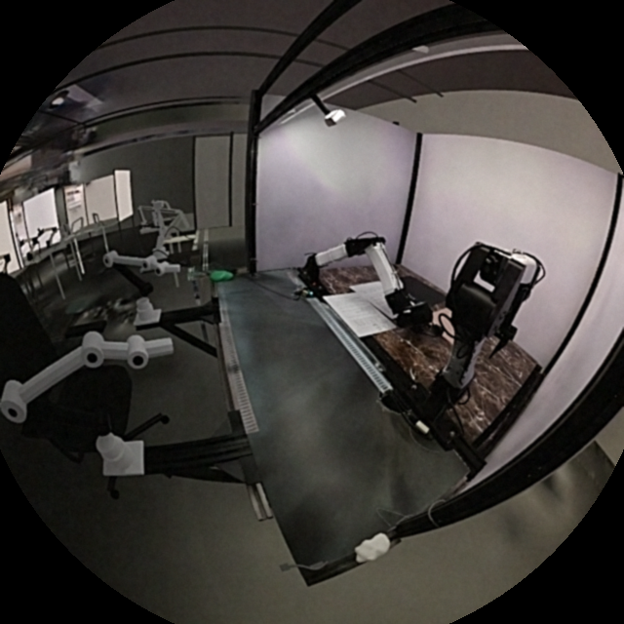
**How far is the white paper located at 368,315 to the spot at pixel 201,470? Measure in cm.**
About 79.7 centimeters.

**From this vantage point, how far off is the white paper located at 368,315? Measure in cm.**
I'd say 93.3 centimeters.

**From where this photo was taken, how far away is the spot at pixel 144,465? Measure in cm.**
It's roughly 33.8 centimeters from the lens.

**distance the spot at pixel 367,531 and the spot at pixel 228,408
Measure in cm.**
My estimate is 41.9 centimeters.

